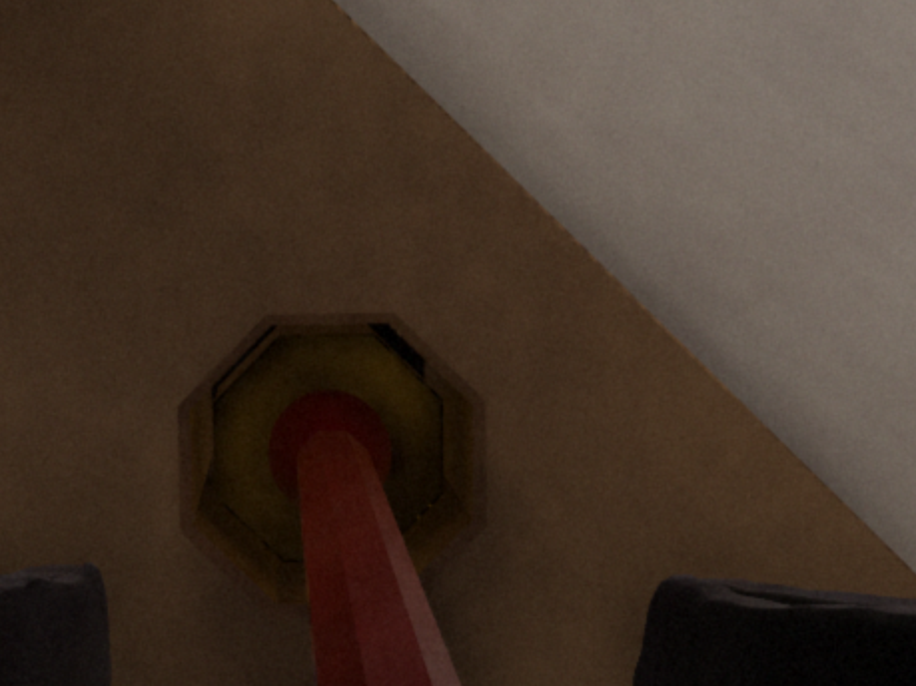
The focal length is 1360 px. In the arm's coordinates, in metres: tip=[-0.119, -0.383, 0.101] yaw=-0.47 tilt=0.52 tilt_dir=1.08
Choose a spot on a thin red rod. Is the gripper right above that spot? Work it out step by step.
Thin red rod: pixel (290, 443)
Spot straight below the gripper: (368, 458)
Gap right in the picture ≈ -0.007 m
Gap up in the picture ≈ 0.001 m
Picture right, in the arm's axes = (cos(yaw), sin(yaw)) = (cos(-0.47), sin(-0.47)) = (0.892, -0.453)
Picture up, in the arm's axes = (-sin(yaw), cos(yaw)) = (0.453, 0.892)
Move = gap right · picture right + gap up · picture up = -0.007 · (0.892, -0.453) + 0.001 · (0.453, 0.892) = (-0.006, 0.004) m
New position = tip + move = (-0.119, -0.383) + (-0.006, 0.004) = (-0.125, -0.379) m
Distance to move = √((-0.006)² + 0.004²) = 0.007 m
Lined up (within 0.02 m)? 0.007 < 0.02, so yes
